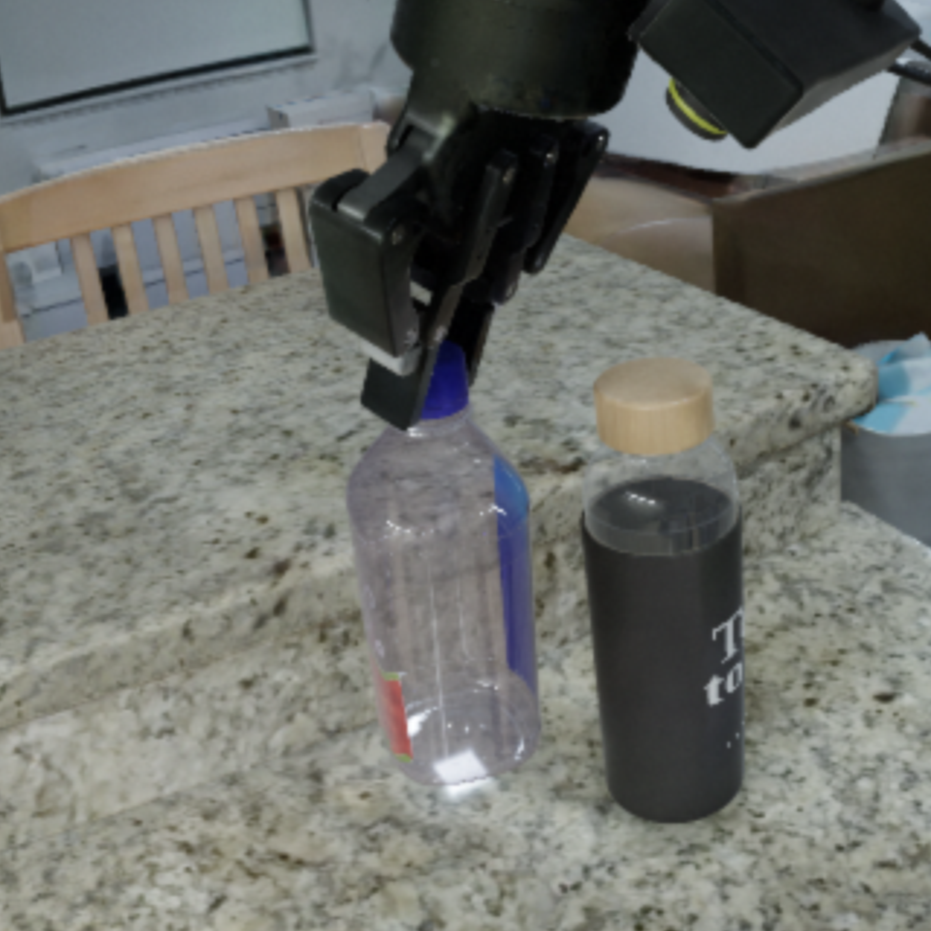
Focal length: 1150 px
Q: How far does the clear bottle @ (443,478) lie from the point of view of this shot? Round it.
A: The camera is 16 inches from the clear bottle @ (443,478).
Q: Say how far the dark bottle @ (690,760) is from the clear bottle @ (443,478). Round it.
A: About 8 inches, straight-line.
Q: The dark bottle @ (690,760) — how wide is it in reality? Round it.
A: It measures about 3 inches.
